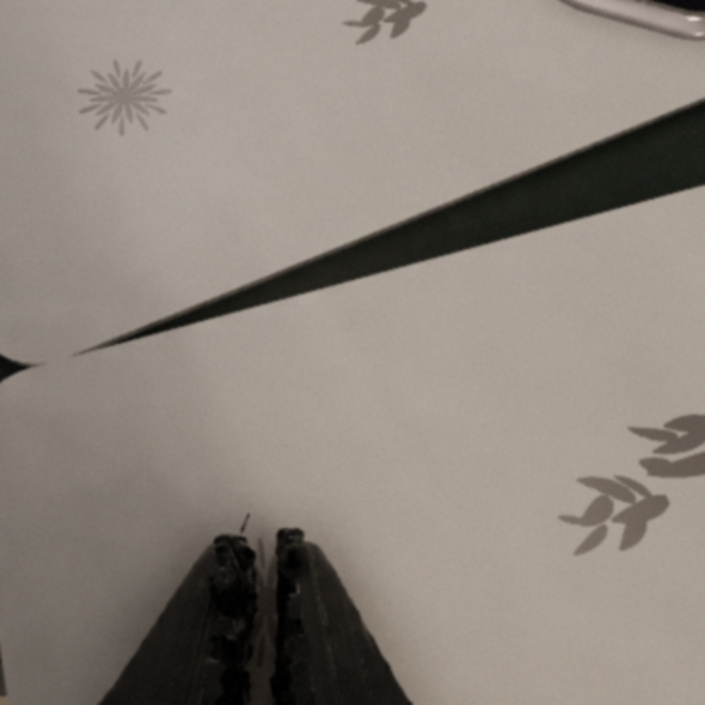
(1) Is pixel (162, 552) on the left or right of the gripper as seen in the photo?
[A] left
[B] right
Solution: A
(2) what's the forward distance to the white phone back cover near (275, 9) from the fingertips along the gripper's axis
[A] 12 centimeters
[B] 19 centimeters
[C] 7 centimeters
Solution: C
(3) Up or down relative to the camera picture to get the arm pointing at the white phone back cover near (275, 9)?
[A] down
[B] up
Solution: B
